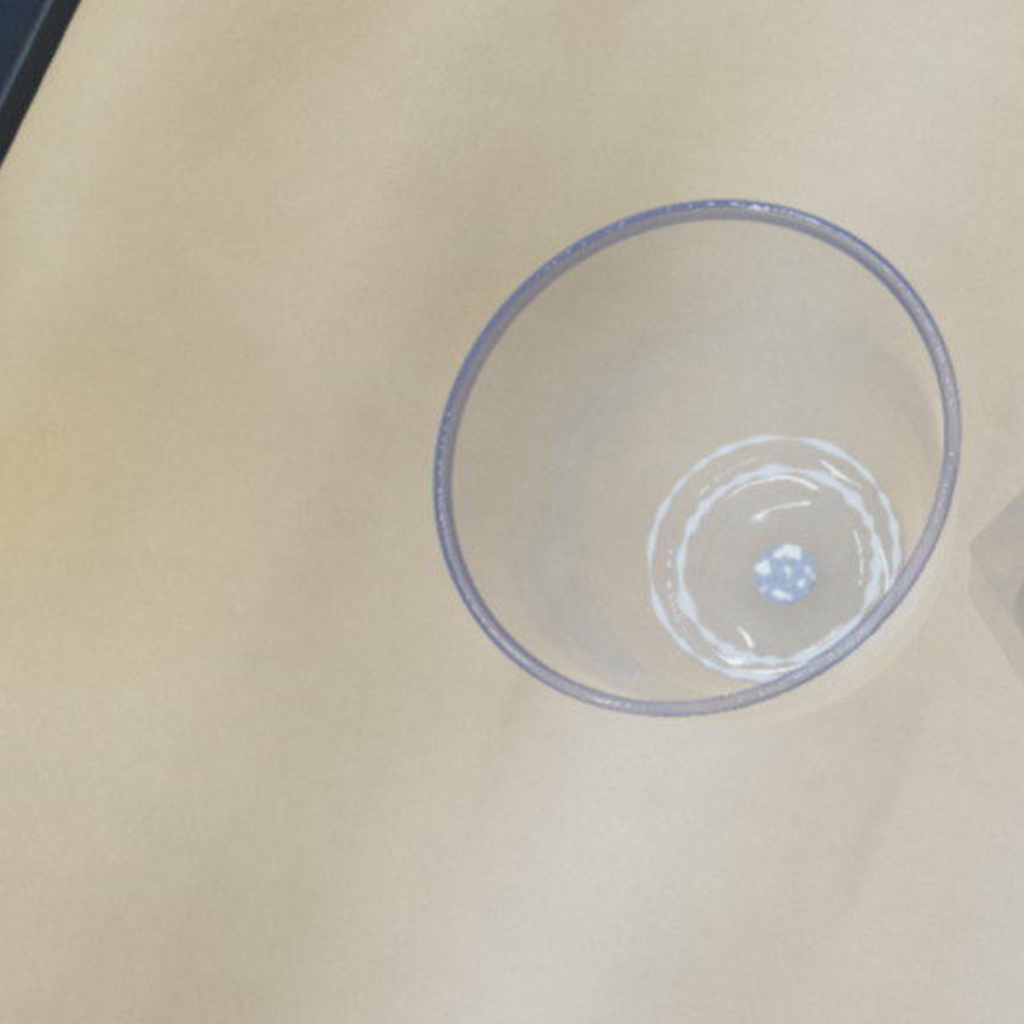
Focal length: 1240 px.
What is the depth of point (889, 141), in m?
0.287
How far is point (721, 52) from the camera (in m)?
0.311
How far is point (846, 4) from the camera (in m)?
0.300
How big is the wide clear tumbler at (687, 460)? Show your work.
True size ≈ 8.5 cm
Edges: (435, 449), (959, 473)
Apparent size = √((959 - 435)² + (473 - 449)²) = 525 px
